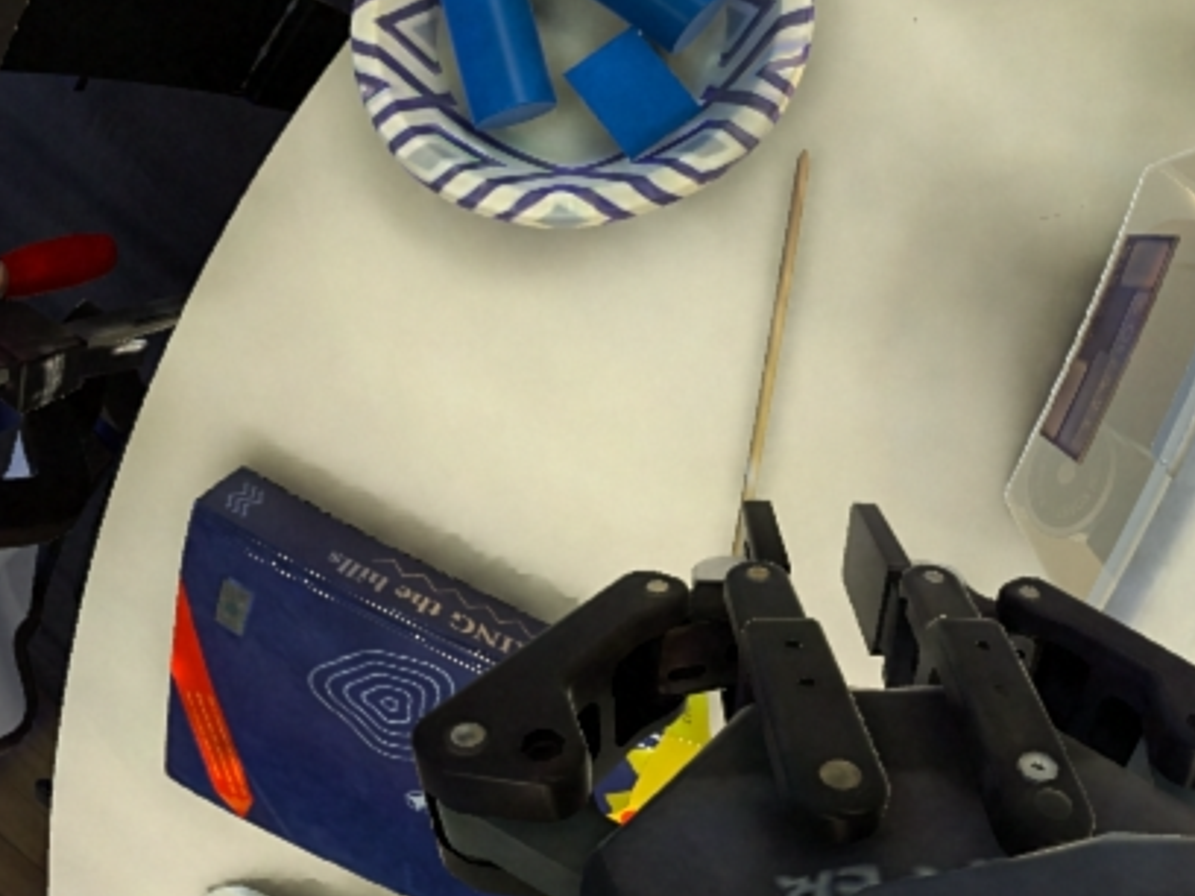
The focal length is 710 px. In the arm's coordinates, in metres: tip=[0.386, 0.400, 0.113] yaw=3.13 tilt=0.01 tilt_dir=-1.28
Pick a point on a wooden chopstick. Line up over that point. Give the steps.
Wooden chopstick: pixel (751, 487)
Where the gripper would land: (765, 424)
Gap right in the picture ≈ -0.004 m
Gap up in the picture ≈ -0.026 m
Picture right, in the arm's axes = (cos(yaw), sin(yaw)) = (cos(3.13), sin(3.13)) = (-1.000, 0.012)
Picture up, in the arm's axes = (-sin(yaw), cos(yaw)) = (-0.012, -1.000)
Move = gap right · picture right + gap up · picture up = -0.004 · (-1.000, 0.012) + (-0.026) · (-0.012, -1.000) = (0.004, 0.026) m
Target = tip + move = (0.386, 0.400) + (0.004, 0.026) = (0.390, 0.426) m
Distance to move = √(0.004² + 0.026²) = 0.026 m
Already lined up (within 0.02 m)? 0.026 ≥ 0.02, so no
